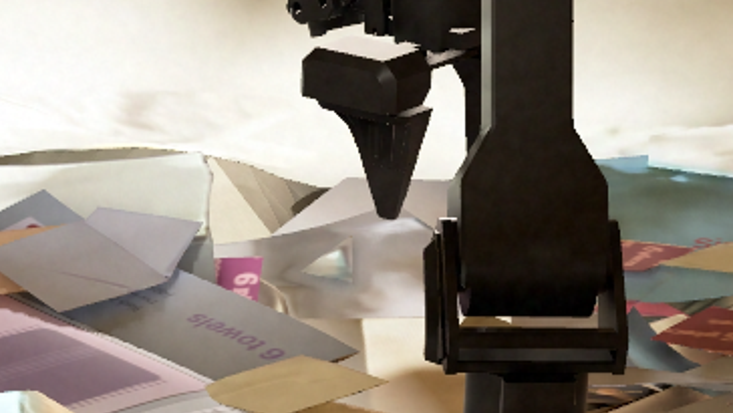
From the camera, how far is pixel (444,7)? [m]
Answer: 2.07 m
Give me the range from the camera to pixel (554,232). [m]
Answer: 1.76 m
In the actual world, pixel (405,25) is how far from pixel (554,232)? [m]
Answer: 0.34 m
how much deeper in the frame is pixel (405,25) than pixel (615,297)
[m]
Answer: 0.32 m
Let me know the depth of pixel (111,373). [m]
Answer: 2.03 m
